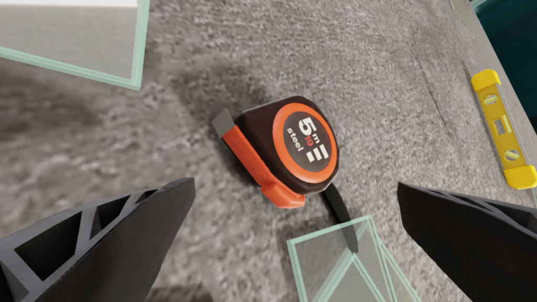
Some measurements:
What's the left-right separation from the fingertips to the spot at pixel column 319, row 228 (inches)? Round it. 1 inch to the right
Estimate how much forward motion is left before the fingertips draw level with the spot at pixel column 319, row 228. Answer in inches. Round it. 3 inches
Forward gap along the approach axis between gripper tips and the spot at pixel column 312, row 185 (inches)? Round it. 2 inches
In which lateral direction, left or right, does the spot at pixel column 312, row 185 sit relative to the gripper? Right
